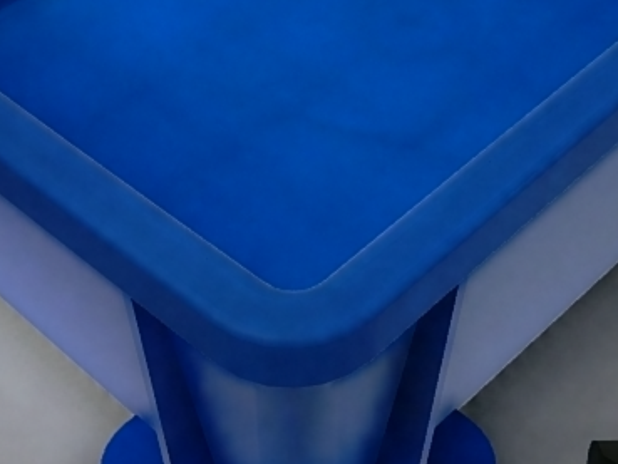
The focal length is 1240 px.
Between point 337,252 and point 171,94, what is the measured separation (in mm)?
52

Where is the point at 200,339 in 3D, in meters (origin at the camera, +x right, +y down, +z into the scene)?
(-0.010, 0.010, 0.117)

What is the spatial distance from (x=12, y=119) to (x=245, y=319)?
37 mm

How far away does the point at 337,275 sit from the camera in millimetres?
117

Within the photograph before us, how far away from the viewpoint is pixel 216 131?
0.234m

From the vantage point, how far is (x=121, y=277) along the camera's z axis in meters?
0.122

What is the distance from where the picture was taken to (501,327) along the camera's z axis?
0.581 ft

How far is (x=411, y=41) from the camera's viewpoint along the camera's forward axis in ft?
0.827

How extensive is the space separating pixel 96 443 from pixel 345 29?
106mm

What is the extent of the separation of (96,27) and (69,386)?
8.7 centimetres

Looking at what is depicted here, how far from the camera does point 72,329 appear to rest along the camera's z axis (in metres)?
0.179

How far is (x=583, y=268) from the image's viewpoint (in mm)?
194

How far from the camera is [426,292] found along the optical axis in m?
0.120

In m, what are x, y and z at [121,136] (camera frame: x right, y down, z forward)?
(-0.035, -0.018, 0.233)

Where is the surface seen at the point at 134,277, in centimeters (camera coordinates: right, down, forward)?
(-1.7, 0.4, 12.0)

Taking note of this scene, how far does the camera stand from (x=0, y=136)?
129mm
